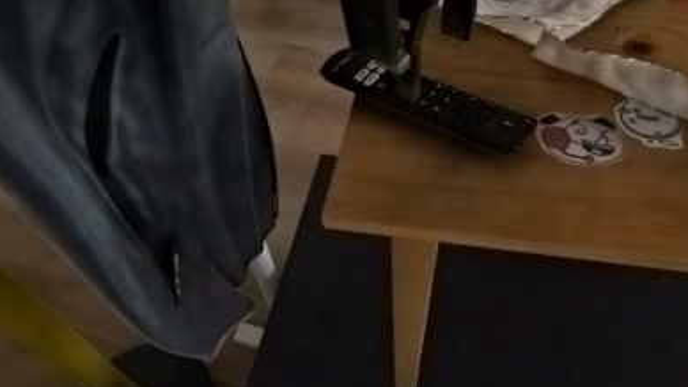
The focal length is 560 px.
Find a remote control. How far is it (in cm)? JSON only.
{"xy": [495, 125], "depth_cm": 35.8}
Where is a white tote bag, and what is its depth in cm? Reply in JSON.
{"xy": [541, 6], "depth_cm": 44.3}
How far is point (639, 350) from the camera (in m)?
0.811
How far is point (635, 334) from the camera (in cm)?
82.6
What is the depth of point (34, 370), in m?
1.337
